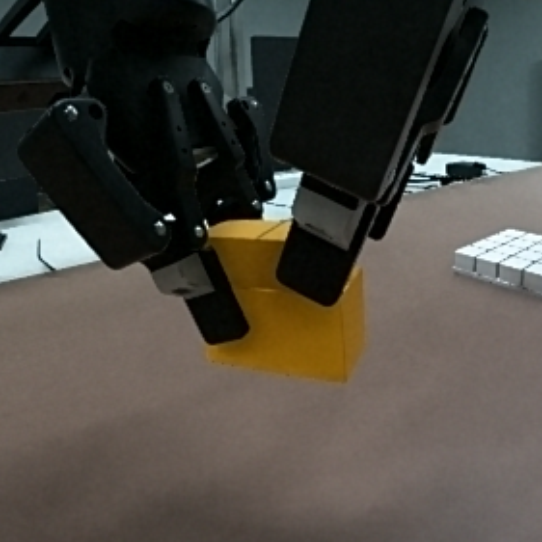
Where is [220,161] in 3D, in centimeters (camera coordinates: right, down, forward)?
(-2.2, -4.7, 18.3)

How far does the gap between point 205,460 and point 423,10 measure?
0.256 metres

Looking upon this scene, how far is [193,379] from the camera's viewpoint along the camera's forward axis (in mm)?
336

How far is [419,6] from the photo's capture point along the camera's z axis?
0.063 meters

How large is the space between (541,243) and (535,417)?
0.306 meters

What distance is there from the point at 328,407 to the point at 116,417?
15.2cm

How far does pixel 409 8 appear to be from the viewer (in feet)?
0.209

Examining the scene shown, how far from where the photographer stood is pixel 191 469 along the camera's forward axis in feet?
0.791

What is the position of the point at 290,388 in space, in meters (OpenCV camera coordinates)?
(0.012, 0.087, 0.312)

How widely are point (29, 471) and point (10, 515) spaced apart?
0.130ft

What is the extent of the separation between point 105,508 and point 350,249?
0.206 m

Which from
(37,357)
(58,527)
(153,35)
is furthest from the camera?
(37,357)

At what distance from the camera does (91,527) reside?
7.78 inches

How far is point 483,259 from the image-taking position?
43.6 cm

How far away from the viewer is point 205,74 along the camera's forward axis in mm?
188

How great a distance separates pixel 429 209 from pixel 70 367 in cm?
67.6

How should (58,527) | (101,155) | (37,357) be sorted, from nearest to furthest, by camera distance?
1. (101,155)
2. (58,527)
3. (37,357)

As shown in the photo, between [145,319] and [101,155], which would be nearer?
[101,155]

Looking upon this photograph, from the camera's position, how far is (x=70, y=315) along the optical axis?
46.8 centimetres

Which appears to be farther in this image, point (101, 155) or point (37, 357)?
point (37, 357)

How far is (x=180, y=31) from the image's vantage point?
16.0cm

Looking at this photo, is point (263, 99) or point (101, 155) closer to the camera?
point (101, 155)

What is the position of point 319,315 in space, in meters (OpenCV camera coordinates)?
(0.017, 0.016, 0.155)
